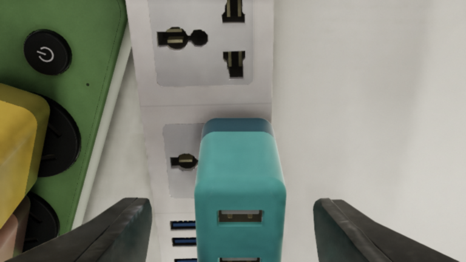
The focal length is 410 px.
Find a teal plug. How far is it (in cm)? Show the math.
Pixel: (257, 188)
Edge pixels: (194, 189), (286, 189)
Span in the image = 286 - 194 = 92 px
Physical span ≈ 2.6 cm
Distance from the camera = focal length × physical span / span in the image = 410 × 2.6 / 92 = 11.6 cm
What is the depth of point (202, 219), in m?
0.119
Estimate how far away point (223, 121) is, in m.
0.148
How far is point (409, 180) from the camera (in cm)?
20.6
